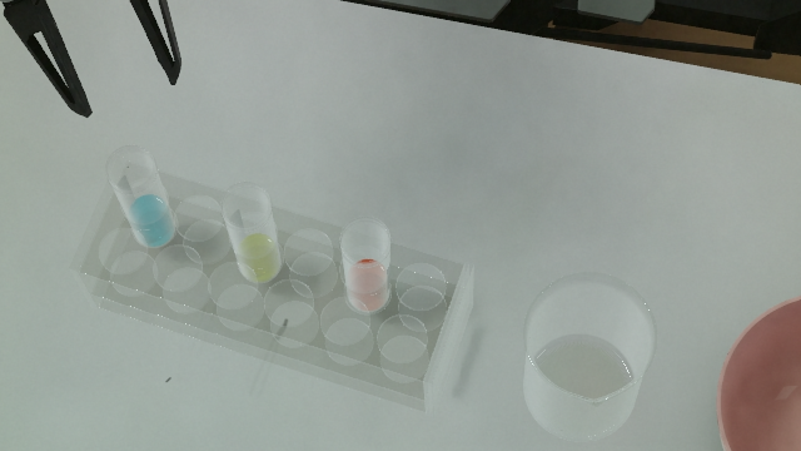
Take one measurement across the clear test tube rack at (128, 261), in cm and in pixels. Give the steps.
Physical span ≈ 24.6 cm
Opposite edges: (87, 223), (460, 343)
Span in the image = √((460 − 87)² + (343 − 223)²) = 392 px
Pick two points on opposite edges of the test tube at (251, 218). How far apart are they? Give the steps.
Physical span ≈ 2.9 cm
Opposite edges: (225, 222), (272, 216)
Span in the image = √((272 − 225)² + (222 − 216)²) = 47 px
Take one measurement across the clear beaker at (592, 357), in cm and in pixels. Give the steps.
Physical span ≈ 7.5 cm
Opposite edges: (525, 357), (654, 357)
Span in the image = 654 − 525 = 129 px
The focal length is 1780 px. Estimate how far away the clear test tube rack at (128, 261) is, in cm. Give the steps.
Distance from the camera = focal length × physical span ÷ span in the image = 1780 × 24.6 ÷ 392 = 111.7 cm
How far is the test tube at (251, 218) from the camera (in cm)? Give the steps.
Distance from the camera = focal length × physical span ÷ span in the image = 1780 × 2.9 ÷ 47 = 109.8 cm
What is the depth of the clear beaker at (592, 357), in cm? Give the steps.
Distance from the camera = focal length × physical span ÷ span in the image = 1780 × 7.5 ÷ 129 = 103.5 cm
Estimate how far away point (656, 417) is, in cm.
113.3
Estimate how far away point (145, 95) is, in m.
1.23
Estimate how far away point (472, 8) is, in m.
1.33
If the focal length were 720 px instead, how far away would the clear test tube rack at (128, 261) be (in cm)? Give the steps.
Distance from the camera = focal length × physical span ÷ span in the image = 720 × 24.6 ÷ 392 = 45.2 cm
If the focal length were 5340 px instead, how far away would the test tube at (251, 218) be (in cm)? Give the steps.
Distance from the camera = focal length × physical span ÷ span in the image = 5340 × 2.9 ÷ 47 = 329.5 cm
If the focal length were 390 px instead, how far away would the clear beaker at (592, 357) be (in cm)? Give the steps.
Distance from the camera = focal length × physical span ÷ span in the image = 390 × 7.5 ÷ 129 = 22.7 cm
